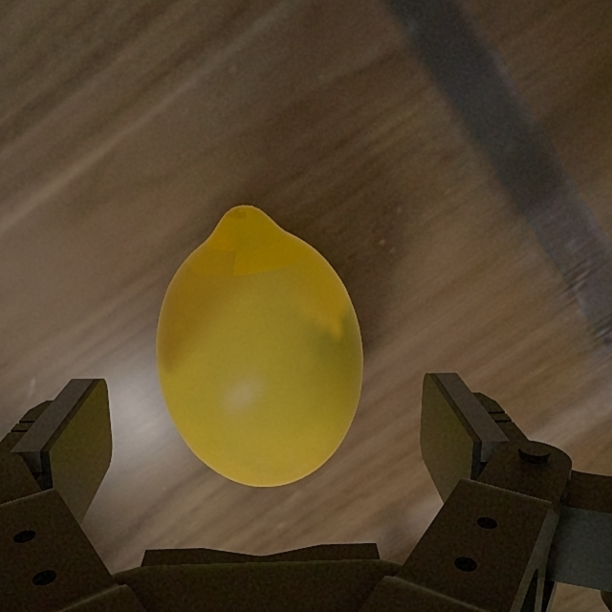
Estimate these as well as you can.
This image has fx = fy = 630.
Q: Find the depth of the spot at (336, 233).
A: 203mm
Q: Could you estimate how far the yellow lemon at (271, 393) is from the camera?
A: 153mm
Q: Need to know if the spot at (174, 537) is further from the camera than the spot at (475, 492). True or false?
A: true
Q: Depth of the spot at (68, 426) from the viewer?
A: 118mm
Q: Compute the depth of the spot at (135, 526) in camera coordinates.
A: 227mm
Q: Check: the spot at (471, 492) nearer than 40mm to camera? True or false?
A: false
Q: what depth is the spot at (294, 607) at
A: 72mm
